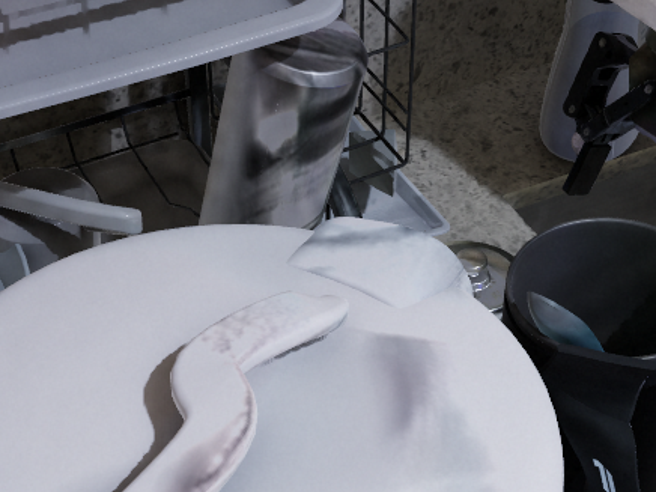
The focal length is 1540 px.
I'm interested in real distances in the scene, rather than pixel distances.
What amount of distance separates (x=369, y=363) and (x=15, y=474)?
0.14m

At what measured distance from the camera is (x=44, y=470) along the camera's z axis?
1.808ft

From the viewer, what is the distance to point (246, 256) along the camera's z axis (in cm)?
64.6

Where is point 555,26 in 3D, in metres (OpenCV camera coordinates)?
(0.173, -0.167, 1.173)

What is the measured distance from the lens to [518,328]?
0.72 metres

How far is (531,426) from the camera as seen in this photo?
1.884ft

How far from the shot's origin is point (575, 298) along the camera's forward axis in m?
0.81

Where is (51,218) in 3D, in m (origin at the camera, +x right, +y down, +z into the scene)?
(-0.152, -0.015, 0.849)

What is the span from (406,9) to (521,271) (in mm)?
383

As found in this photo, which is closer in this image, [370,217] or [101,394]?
[101,394]

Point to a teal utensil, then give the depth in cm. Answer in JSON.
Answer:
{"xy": [580, 333], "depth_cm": 69.5}

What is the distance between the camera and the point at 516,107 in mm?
1149

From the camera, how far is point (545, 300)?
0.70 m

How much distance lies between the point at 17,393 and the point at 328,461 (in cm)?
12.4

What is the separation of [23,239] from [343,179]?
18.7 cm

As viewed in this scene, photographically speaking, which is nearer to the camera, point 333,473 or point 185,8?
point 333,473

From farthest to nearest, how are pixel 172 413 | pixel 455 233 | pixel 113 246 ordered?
pixel 455 233, pixel 113 246, pixel 172 413

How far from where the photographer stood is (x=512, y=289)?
756 mm
